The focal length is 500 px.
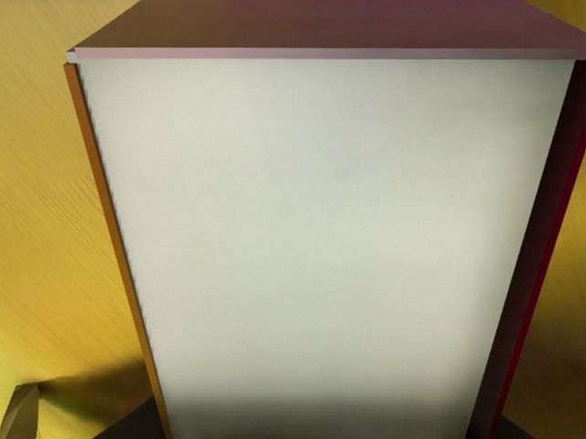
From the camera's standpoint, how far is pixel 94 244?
40.7 centimetres

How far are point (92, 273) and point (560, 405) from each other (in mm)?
466

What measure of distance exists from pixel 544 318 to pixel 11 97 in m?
0.45

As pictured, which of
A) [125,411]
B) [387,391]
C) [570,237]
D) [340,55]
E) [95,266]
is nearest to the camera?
[340,55]

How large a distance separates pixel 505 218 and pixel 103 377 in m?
0.52

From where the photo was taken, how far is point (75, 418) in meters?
0.54

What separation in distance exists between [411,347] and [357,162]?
2.4 centimetres

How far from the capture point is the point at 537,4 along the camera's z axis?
0.29m

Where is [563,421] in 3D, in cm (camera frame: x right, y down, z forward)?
(28.1, 20.9, 50.3)

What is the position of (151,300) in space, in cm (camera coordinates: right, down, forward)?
(-1.4, 0.8, 5.2)

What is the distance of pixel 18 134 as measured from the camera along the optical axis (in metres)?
0.36

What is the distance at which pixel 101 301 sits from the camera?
0.44m

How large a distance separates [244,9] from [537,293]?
0.04 meters

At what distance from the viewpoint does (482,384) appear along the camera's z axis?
0.06 m

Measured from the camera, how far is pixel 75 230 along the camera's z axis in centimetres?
40.0

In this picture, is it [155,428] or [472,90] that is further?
[155,428]

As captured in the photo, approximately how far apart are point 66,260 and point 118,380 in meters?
0.15

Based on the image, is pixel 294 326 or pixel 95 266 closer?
pixel 294 326

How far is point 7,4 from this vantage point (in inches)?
12.14

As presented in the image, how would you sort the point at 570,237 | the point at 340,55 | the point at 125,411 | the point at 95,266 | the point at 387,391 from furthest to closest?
the point at 125,411 → the point at 95,266 → the point at 570,237 → the point at 387,391 → the point at 340,55

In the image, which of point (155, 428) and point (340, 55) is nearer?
point (340, 55)

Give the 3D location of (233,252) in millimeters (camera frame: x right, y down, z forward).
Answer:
(-6, 3, 48)

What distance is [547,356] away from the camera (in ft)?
1.48
